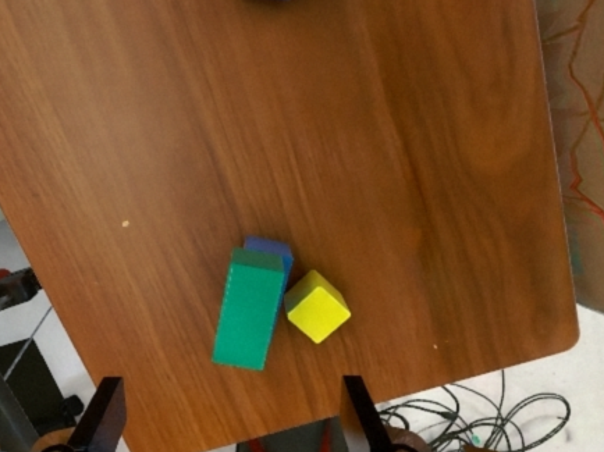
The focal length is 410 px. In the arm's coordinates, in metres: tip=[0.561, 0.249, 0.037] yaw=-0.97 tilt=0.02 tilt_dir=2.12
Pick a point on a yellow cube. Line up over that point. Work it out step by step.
Yellow cube: pixel (302, 305)
Where the gripper would land: (236, 323)
Error right in the image: about 0.039 m
Error up in the image: about -0.004 m
Image right, in the arm's axes = (cos(yaw), sin(yaw)) = (cos(-0.97), sin(-0.97)) = (0.565, -0.825)
Image up, in the arm's axes = (-sin(yaw), cos(yaw)) = (0.825, 0.565)
Move = error right * image right + error up * image up = 0.039 * (0.565, -0.825) + (-0.004) * (0.825, 0.565) = (0.019, -0.034) m
New position = tip + move = (0.561, 0.249) + (0.019, -0.034) = (0.580, 0.215) m
Distance to move = sqrt(0.019^2 + (-0.034)^2) = 0.039 m
Lined up already (within 0.02 m)? 0.039 >= 0.02, so no
